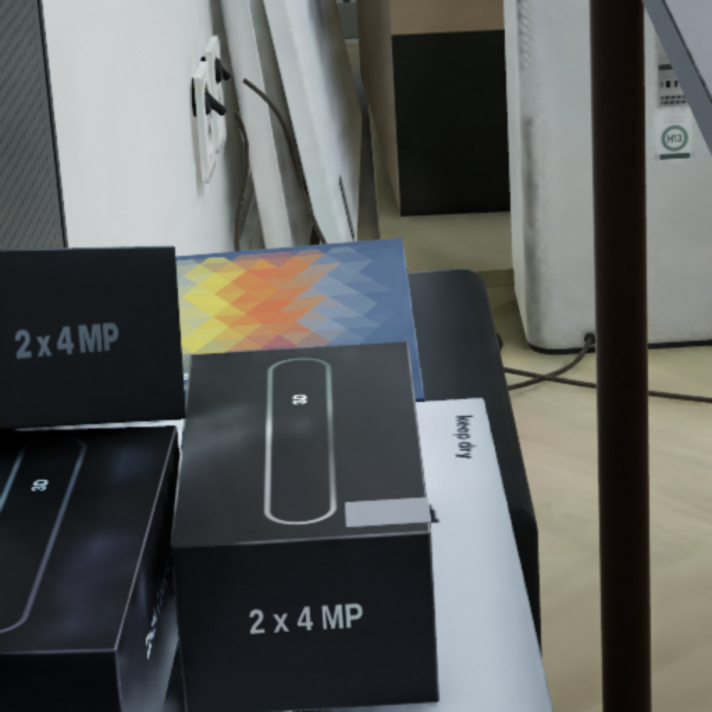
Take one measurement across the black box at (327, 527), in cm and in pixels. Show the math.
Real span ≈ 10.1 cm
Endpoints: (171, 537), (430, 521)
Span in the image = sqrt((430 - 171)^2 + (537 - 521)^2) = 259 px
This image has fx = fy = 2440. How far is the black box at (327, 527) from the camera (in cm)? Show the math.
Depth = focal length * real span / span in the image = 2440 * 10.1 / 259 = 95.2 cm
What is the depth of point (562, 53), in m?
2.614
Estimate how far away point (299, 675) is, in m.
0.959
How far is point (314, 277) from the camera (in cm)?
149.3
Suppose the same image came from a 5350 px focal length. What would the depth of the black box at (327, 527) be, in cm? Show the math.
Depth = focal length * real span / span in the image = 5350 * 10.1 / 259 = 208.6 cm
